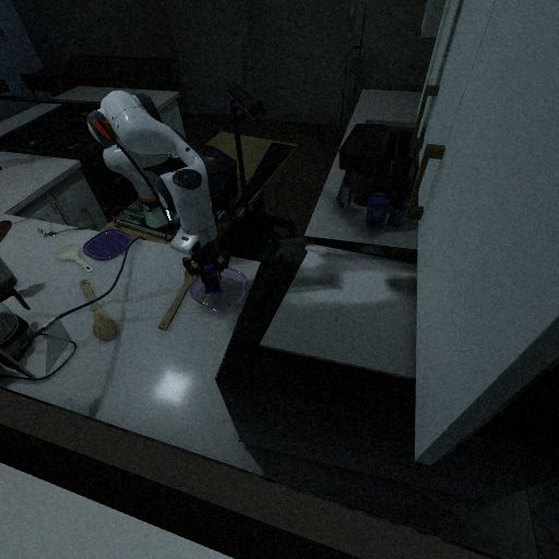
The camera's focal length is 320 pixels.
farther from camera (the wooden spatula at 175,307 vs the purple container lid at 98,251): the purple container lid
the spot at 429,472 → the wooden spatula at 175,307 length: 79cm
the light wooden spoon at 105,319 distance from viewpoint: 99cm
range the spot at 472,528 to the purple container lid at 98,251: 135cm
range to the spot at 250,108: 89cm
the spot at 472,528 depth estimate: 62cm
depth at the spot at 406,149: 142cm
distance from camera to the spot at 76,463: 156cm
